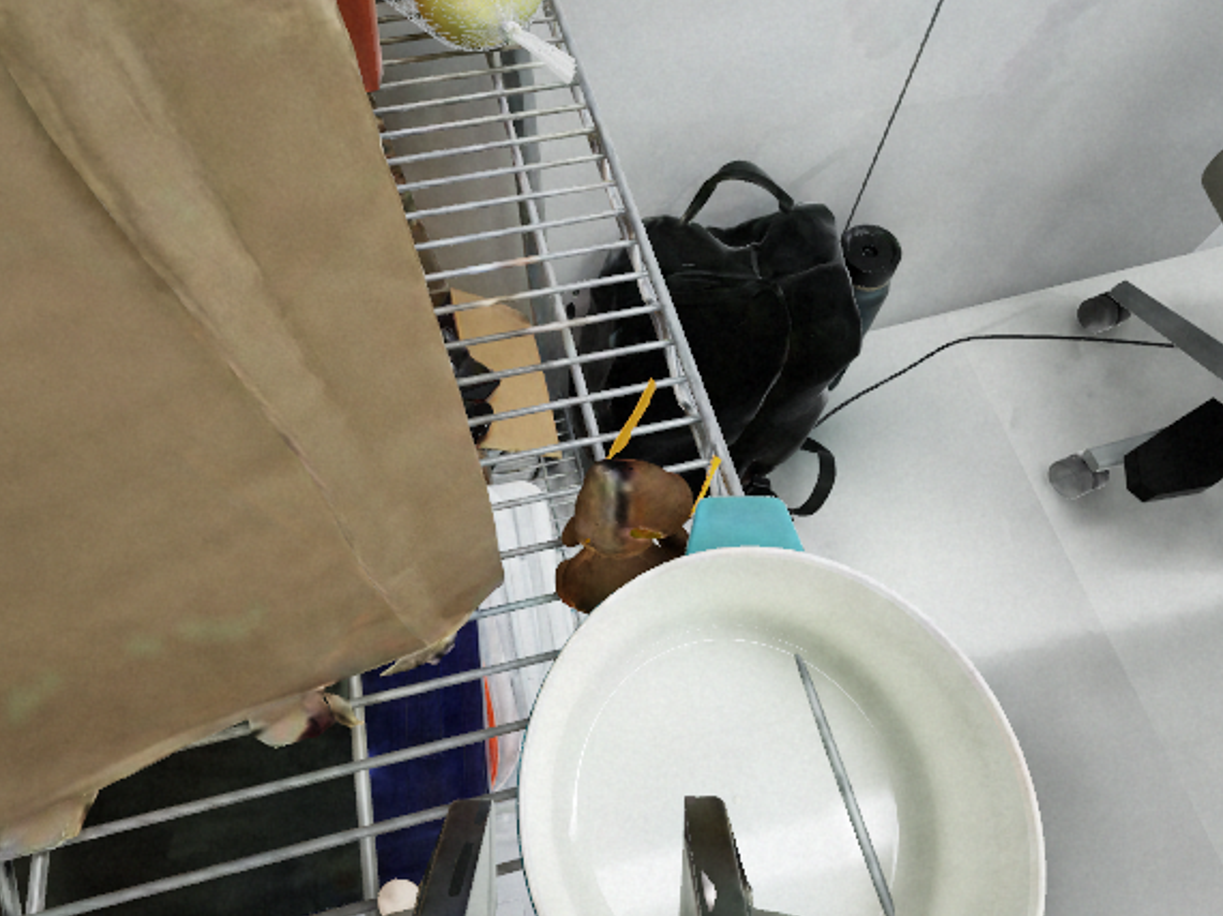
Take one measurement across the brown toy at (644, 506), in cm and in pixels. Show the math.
Real span ≈ 3.8 cm
Edges: (583, 482), (686, 523)
Span in pixels = sqrt((686 - 583)^2 + (523 - 482)^2) = 111 px
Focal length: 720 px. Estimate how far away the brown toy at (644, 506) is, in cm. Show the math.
Depth = focal length * real span / span in pixels = 720 * 3.8 / 111 = 24.6 cm
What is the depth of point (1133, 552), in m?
1.049
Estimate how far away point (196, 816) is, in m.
0.535
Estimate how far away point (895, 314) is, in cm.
120.7
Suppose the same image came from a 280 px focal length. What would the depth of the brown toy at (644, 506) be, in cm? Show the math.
Depth = focal length * real span / span in pixels = 280 * 3.8 / 111 = 9.6 cm
